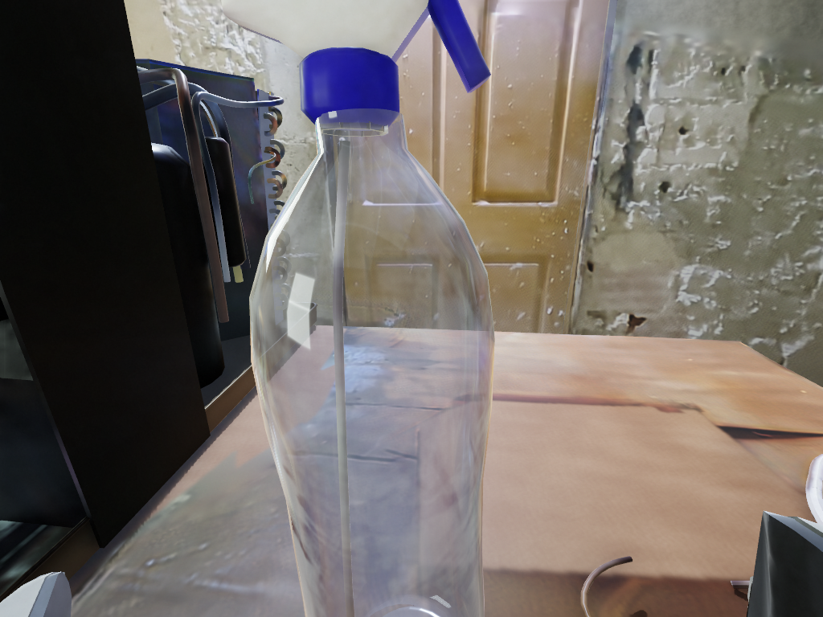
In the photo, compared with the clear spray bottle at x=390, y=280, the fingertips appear lower.
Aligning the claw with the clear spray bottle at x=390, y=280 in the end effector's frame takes 0.002 m left and 0.062 m up.
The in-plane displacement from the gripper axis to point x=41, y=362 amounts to 0.189 m left and 0.017 m up.
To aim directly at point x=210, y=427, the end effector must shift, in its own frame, down.
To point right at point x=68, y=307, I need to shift 0.187 m left and 0.044 m up.
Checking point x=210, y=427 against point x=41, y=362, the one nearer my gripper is point x=41, y=362.
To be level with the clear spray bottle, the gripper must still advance 0.010 m.
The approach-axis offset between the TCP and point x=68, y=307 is 0.124 m.
